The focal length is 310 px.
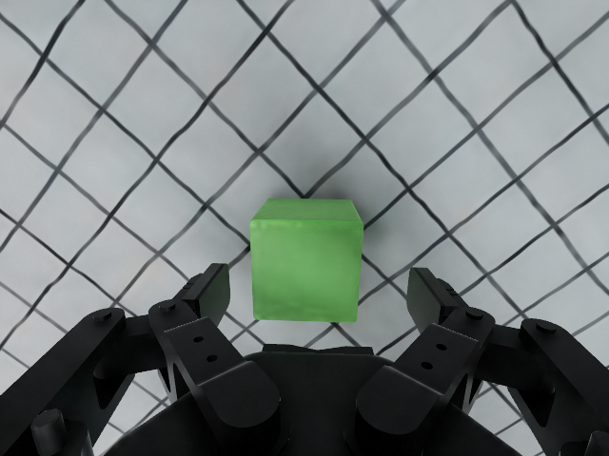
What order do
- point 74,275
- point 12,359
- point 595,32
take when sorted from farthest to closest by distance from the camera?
1. point 12,359
2. point 74,275
3. point 595,32

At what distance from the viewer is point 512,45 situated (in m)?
0.157

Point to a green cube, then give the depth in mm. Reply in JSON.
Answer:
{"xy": [307, 260], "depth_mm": 140}

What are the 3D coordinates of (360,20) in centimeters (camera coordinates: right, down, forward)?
(2.8, -10.5, 15.6)

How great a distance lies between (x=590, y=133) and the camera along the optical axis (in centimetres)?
16.8

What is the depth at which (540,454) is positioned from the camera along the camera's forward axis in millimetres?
236

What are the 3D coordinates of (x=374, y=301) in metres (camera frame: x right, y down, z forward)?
(0.046, 0.048, 0.203)

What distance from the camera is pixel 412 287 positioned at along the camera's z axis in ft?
0.458

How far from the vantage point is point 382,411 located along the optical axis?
0.056m

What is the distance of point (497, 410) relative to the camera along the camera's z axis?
225 millimetres

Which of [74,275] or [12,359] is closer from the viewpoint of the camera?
[74,275]

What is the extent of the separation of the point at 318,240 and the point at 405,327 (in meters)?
0.112

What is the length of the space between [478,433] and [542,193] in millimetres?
167

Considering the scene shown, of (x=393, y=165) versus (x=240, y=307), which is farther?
(x=240, y=307)

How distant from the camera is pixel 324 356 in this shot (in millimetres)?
83

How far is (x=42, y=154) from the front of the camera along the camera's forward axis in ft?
0.599

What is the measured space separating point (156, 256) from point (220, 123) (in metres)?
0.094

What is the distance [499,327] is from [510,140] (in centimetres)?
11.7
